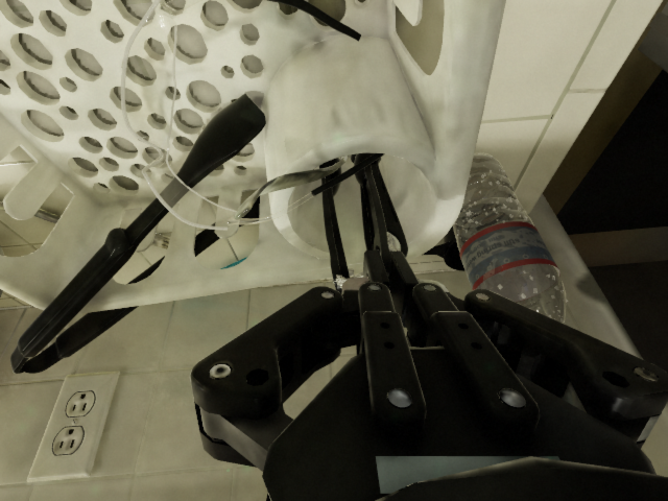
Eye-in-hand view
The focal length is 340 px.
1. Give me the range from the camera to the surface at (348, 33).
(A) 8in
(B) 14in
(A) 8in
2. camera distance: the black handled utensil at (75, 293) less than the metal utensil at (306, 176)?
(A) Yes
(B) No
(B) No
3. How far away from the viewer does the surface at (8, 249) sit?
(A) 15in
(B) 24in
(A) 15in
4. Estimate the camera's range to the surface at (265, 186).
(A) 9in
(B) 6in
(C) 3in
(B) 6in
5. If you measured straight from the metal utensil at (306, 176) to the black handled utensil at (75, 293) with a ruler, what would you get?
(A) 8in
(B) 6in
(A) 8in
6. please estimate depth for the surface at (248, 214)
(A) 20in
(B) 12in
(C) 33in
(D) 54in
(B) 12in
